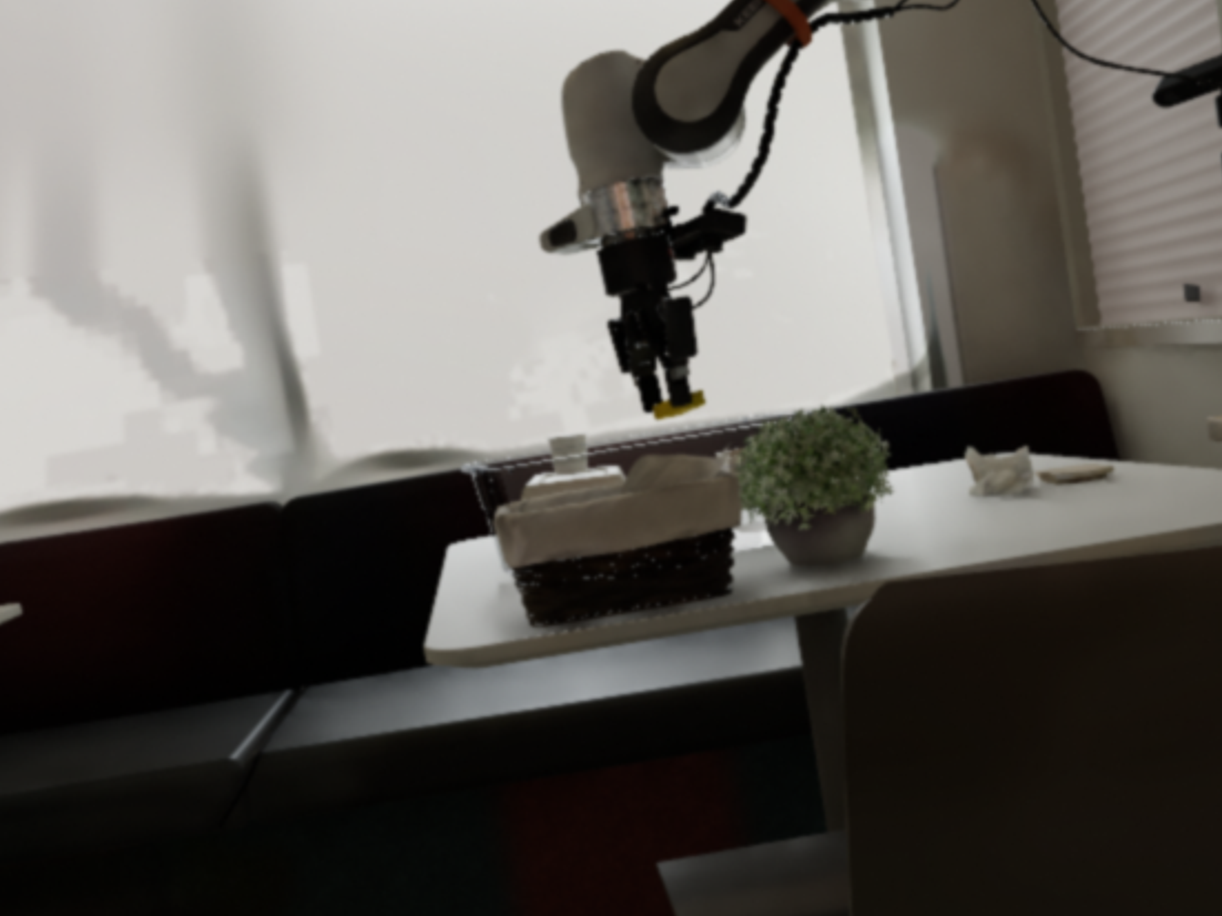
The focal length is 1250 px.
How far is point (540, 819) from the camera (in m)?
1.824
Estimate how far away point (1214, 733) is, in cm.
48.4
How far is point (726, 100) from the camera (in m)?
1.108
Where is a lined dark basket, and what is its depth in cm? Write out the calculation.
Pixel: (544, 542)
Endpoints: (507, 567), (733, 529)
Span in pixels = sqrt((733 - 507)**2 + (567 - 529)**2) = 229 px
True span ~ 17.2 cm
Depth = focal length * true span / span in pixels = 1250 * 17.2 / 229 = 93.9 cm
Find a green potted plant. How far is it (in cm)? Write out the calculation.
Pixel: (826, 455)
Endpoints: (743, 450), (875, 518)
Span in pixels = sqrt((875 - 743)**2 + (518 - 450)**2) = 148 px
True span ~ 12.3 cm
Depth = focal length * true span / span in pixels = 1250 * 12.3 / 148 = 103.9 cm
